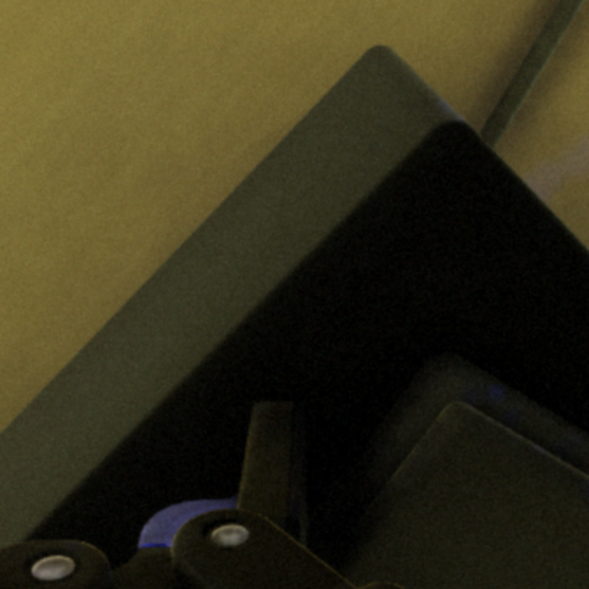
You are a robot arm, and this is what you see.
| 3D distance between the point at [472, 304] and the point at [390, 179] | 1 inch |
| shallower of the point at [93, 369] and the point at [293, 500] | the point at [293, 500] |
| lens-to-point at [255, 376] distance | 6 inches |
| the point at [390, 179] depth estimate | 6 inches |
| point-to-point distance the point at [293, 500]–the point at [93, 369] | 4 inches |
